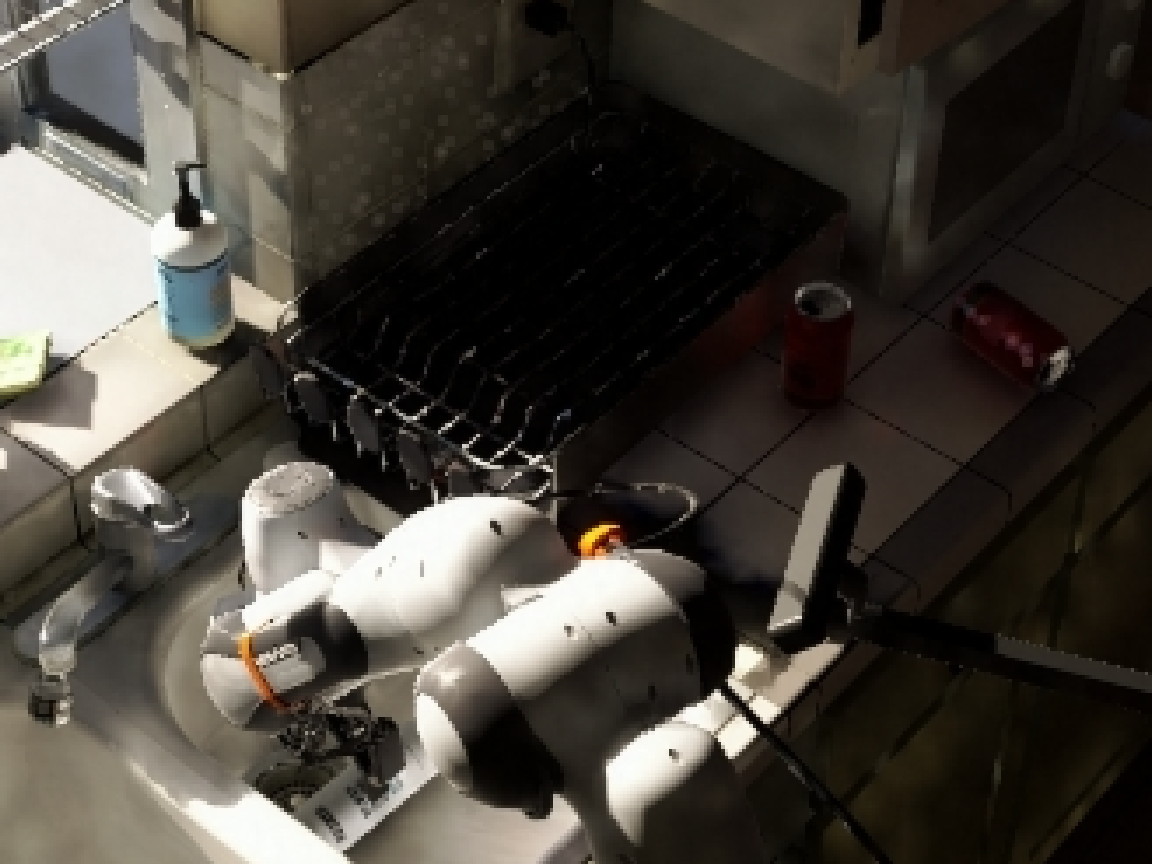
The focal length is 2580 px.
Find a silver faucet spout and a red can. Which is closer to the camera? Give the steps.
Silver faucet spout: pixel (127, 571), depth ≈ 223.5 cm
Red can: pixel (1031, 355), depth ≈ 250.5 cm
Depths: 223.5 < 250.5
Closer: silver faucet spout
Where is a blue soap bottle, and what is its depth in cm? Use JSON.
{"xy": [183, 267], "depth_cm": 234.1}
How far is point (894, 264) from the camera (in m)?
2.578
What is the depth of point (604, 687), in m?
1.624
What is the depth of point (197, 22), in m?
2.323
